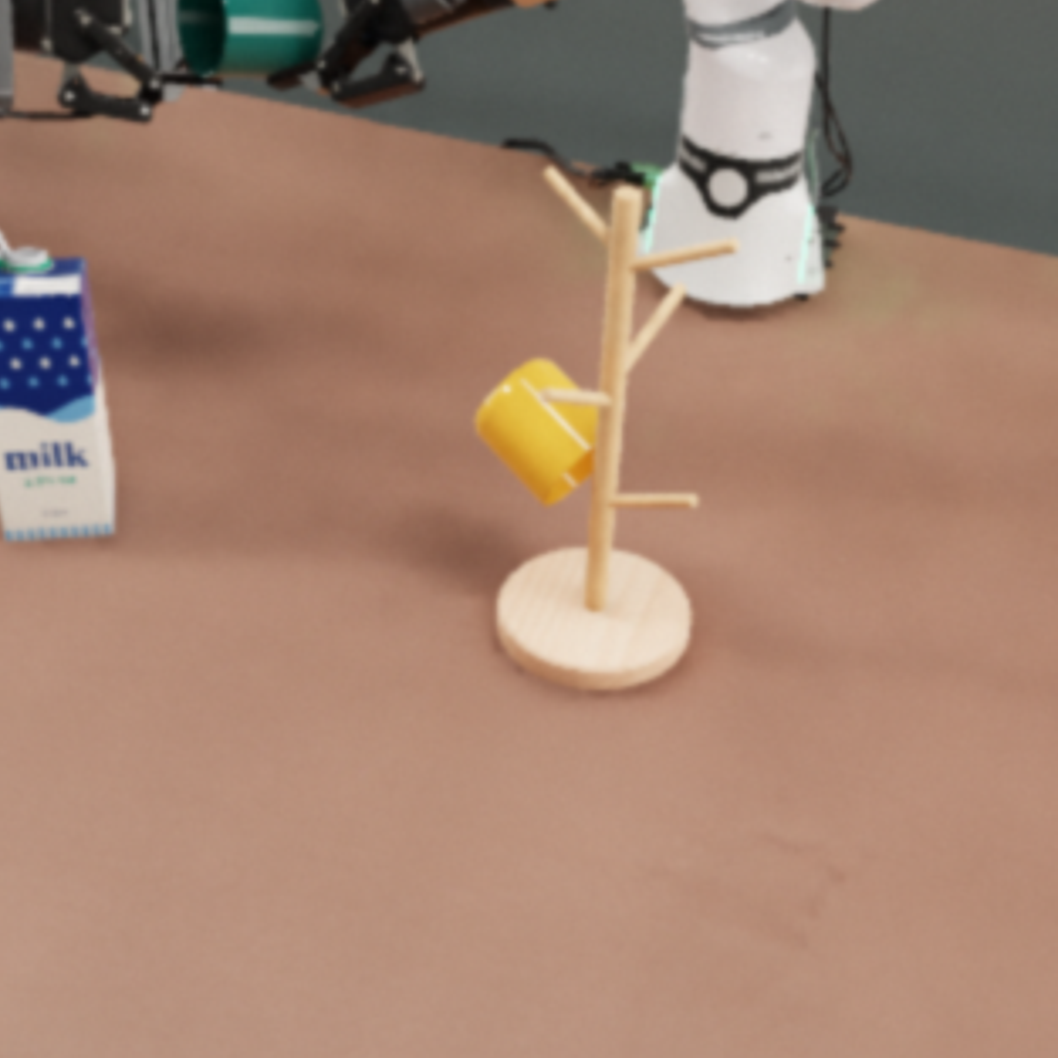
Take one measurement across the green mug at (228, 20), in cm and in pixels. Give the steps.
Real size ≈ 10.2 cm
Edges: (176, 20), (324, 20)
Size in pixels = 324 − 176 = 148 px
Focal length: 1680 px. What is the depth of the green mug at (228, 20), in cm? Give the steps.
Depth = focal length × real size ÷ size in pixels = 1680 × 10.2 ÷ 148 = 115.8 cm
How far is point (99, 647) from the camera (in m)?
1.12
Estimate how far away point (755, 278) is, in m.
1.53
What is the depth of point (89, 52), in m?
1.09
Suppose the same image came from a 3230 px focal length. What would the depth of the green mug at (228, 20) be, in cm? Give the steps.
Depth = focal length × real size ÷ size in pixels = 3230 × 10.2 ÷ 148 = 222.6 cm
